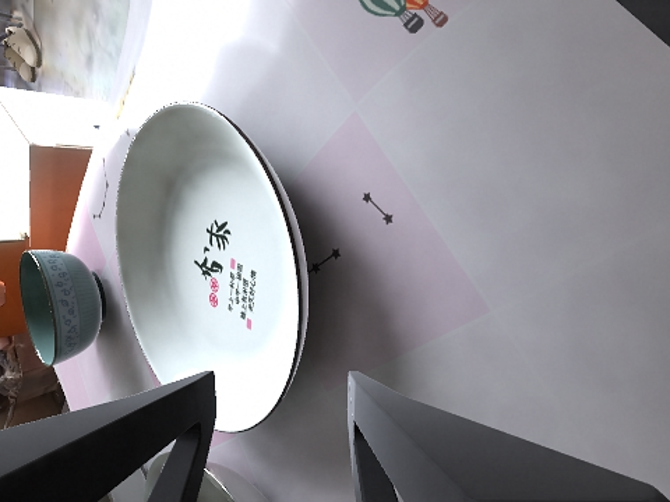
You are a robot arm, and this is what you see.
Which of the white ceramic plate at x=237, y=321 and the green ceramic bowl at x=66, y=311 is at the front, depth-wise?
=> Pretty sure it's the white ceramic plate.
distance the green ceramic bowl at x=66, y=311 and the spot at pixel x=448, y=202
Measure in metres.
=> I'd say 0.331 metres.
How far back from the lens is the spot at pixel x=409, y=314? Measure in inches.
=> Somewhere near 6.2 inches.
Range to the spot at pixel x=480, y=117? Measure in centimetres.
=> 13.7 centimetres, roughly.
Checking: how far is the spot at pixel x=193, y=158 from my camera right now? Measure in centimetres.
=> The spot at pixel x=193, y=158 sits about 22.0 centimetres away.
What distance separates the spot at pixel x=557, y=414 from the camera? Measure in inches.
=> Approximately 5.1 inches.
